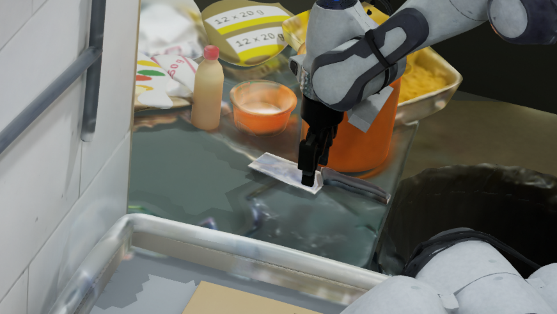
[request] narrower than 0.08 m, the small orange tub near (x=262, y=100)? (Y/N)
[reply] N
